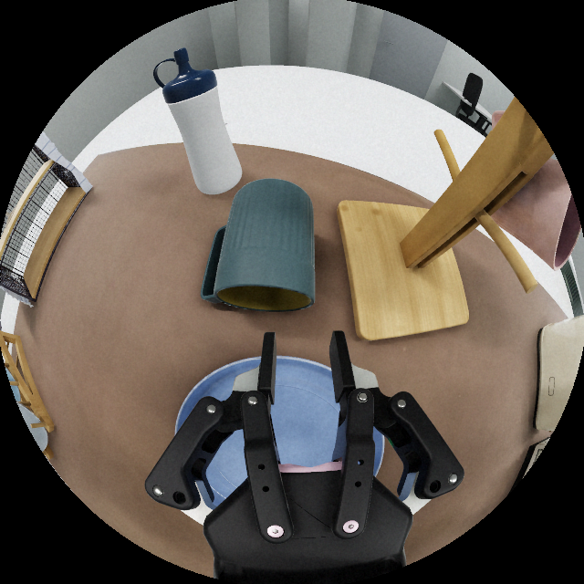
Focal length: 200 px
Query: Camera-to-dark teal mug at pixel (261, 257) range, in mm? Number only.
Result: 129
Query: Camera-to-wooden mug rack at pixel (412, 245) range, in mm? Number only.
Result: 183
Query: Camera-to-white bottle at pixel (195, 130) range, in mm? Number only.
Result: 150
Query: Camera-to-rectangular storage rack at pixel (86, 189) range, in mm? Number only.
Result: 259
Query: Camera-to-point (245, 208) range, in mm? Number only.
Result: 146
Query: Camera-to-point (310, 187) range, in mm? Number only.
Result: 251
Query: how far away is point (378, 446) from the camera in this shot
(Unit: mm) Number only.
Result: 143
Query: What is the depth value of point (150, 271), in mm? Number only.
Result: 213
